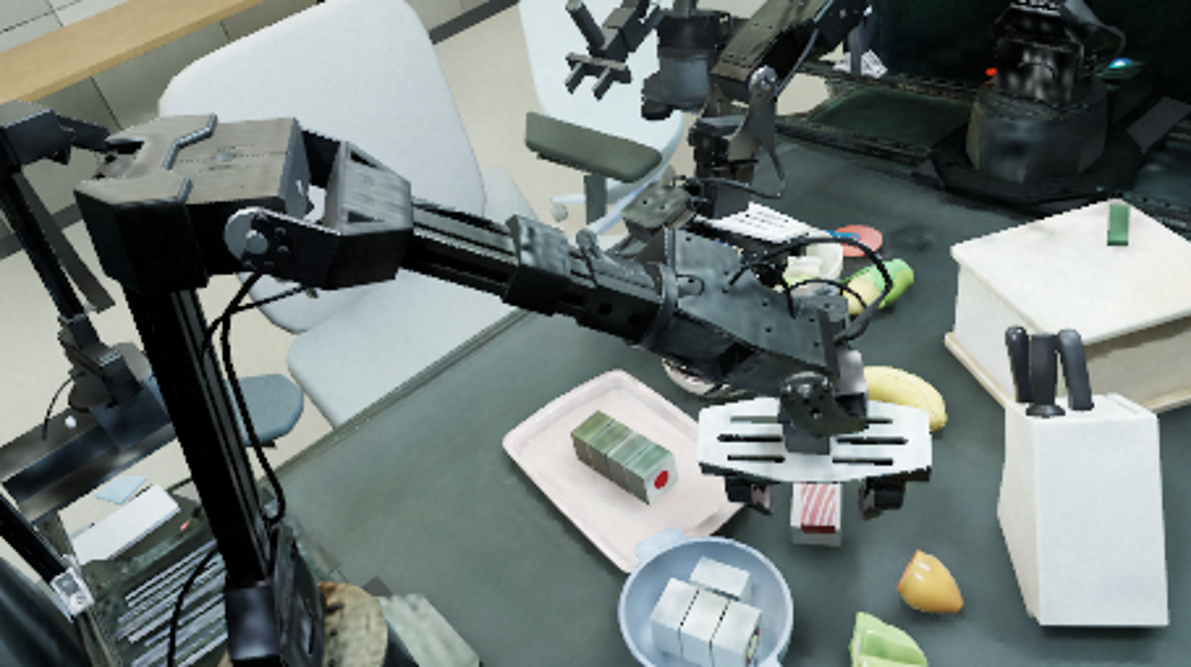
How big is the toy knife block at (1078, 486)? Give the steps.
Real size: about 14.0 cm
Opposite edges: (1075, 410), (1086, 625)
Apparent size = sqrt((1086 - 1075)^2 + (625 - 410)^2) = 215 px
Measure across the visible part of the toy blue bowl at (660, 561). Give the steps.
Real size: about 12.1 cm
Opposite edges: (620, 594), (790, 641)
Apparent size = sqrt((790 - 620)^2 + (641 - 594)^2) = 176 px
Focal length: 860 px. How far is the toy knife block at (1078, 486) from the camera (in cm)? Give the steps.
Depth = focal length * real size / apparent size = 860 * 14.0 / 215 = 56.0 cm
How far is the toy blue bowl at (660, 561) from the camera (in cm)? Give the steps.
Depth = focal length * real size / apparent size = 860 * 12.1 / 176 = 59.1 cm
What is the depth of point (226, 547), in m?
0.486
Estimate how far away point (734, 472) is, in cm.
60.5
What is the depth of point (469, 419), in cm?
89.1
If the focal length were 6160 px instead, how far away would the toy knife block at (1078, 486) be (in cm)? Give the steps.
Depth = focal length * real size / apparent size = 6160 * 14.0 / 215 = 401.1 cm
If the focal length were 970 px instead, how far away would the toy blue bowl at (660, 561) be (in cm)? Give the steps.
Depth = focal length * real size / apparent size = 970 * 12.1 / 176 = 66.7 cm
